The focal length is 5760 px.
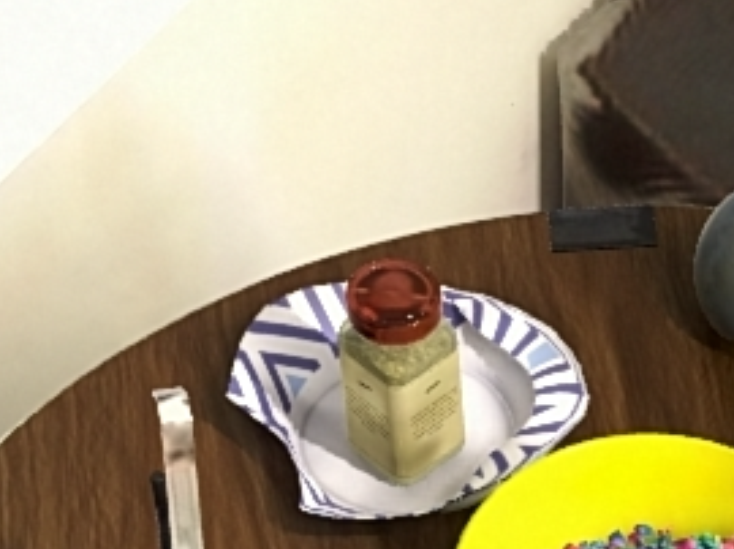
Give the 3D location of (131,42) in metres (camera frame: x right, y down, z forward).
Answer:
(-0.127, -0.126, 3.118)

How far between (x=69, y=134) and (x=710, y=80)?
53.4cm

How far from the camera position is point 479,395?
2678 mm

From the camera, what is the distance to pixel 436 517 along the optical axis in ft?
8.630

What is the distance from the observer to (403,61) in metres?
3.392

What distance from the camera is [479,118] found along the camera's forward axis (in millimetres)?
3512

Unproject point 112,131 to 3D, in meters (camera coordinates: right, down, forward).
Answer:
(-0.138, -0.078, 3.134)

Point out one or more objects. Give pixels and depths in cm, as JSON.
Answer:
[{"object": "yellow bowl", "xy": [523, 528], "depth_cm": 256.4}]

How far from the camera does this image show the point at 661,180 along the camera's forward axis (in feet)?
11.482

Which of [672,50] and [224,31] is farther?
[672,50]

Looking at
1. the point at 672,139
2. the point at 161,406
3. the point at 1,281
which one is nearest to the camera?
the point at 161,406

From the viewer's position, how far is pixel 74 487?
8.692 ft

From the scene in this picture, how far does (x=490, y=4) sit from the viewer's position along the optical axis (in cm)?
345.5

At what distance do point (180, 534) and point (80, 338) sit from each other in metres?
0.888

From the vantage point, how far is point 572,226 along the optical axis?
2.750 metres

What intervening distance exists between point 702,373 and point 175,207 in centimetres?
61.4

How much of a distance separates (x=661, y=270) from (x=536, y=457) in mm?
160
